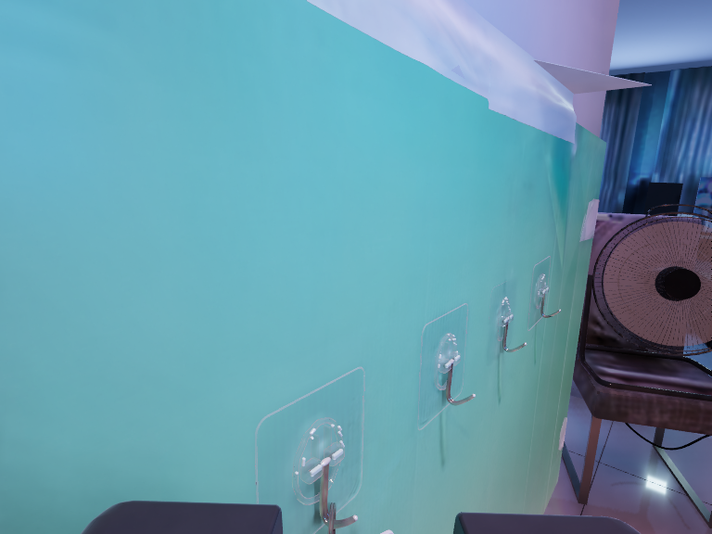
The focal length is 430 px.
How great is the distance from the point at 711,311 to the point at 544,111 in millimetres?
1453

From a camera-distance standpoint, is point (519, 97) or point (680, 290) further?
point (680, 290)

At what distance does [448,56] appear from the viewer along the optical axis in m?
0.197

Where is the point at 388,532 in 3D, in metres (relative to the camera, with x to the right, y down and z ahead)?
(0.013, 0.107, 0.172)

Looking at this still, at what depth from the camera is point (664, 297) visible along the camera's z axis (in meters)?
1.455

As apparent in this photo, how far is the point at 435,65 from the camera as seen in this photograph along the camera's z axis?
189mm

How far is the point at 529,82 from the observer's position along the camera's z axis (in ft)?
0.969

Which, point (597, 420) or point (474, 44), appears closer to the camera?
point (474, 44)

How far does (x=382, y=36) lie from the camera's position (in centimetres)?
15.7

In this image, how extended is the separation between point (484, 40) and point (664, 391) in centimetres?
152.9

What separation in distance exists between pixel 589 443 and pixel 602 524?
1.686 m

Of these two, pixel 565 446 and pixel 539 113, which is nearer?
pixel 539 113

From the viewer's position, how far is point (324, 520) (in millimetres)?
160

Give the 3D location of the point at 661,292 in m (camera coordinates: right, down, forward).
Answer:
(1.006, 0.084, 1.410)

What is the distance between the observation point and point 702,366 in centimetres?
154.4

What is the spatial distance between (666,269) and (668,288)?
6.4 cm

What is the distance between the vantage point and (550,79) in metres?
0.345
